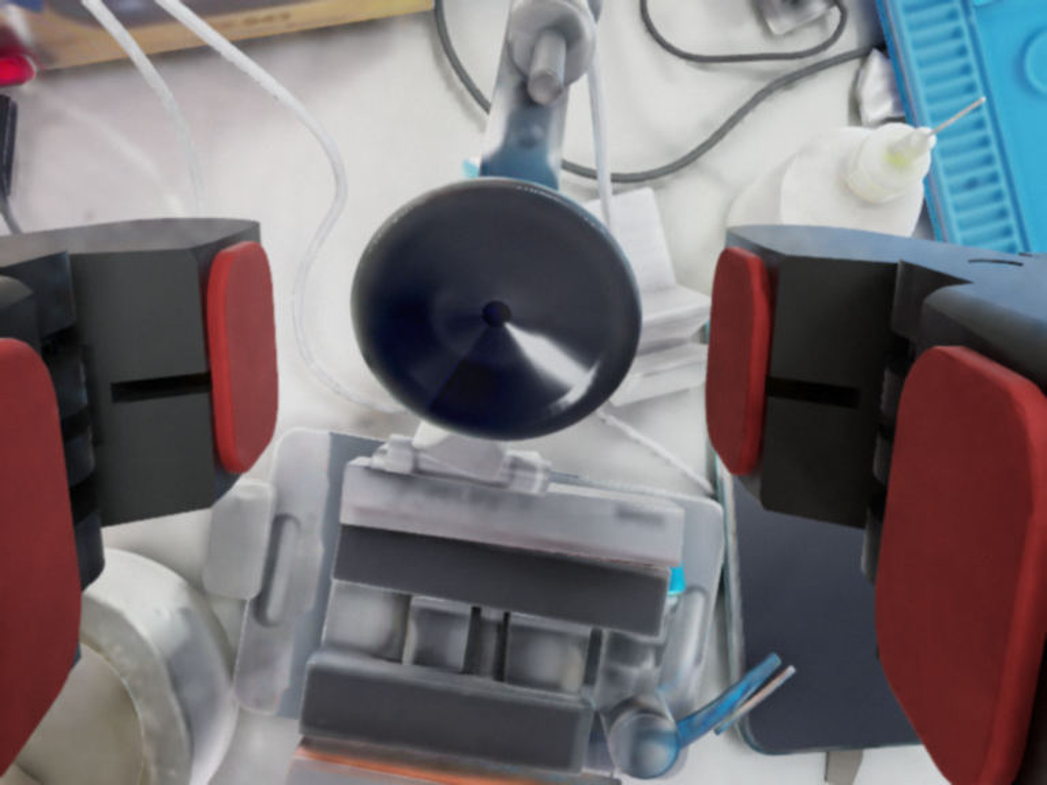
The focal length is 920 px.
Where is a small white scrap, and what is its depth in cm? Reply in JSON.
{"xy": [871, 82], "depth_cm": 33.1}
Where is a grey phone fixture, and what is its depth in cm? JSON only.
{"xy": [438, 660], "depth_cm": 27.7}
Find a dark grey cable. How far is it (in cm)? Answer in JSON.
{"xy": [821, 66], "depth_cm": 33.2}
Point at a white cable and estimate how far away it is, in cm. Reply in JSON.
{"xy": [299, 320], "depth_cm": 29.7}
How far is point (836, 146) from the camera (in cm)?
25.6
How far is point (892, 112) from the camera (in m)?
0.33
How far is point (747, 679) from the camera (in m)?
0.30
